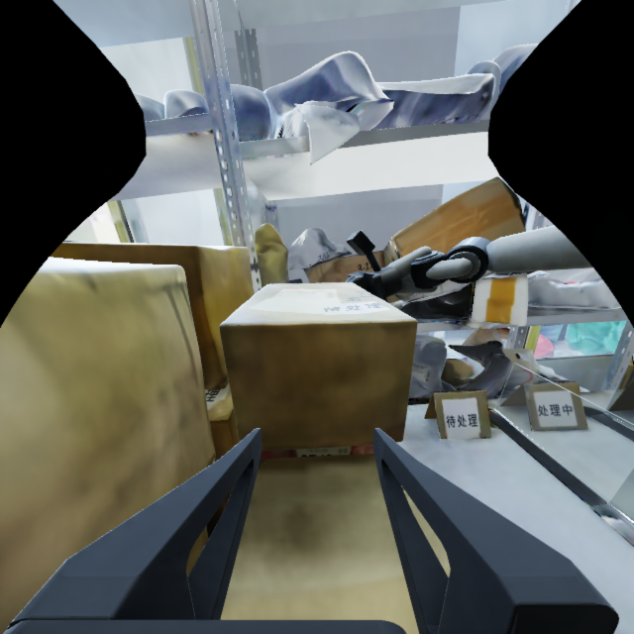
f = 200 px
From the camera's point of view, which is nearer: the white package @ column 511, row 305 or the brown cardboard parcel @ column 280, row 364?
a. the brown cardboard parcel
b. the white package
a. the brown cardboard parcel
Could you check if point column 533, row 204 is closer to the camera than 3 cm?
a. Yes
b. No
a. Yes
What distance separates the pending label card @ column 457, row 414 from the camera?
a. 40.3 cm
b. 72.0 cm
a. 40.3 cm
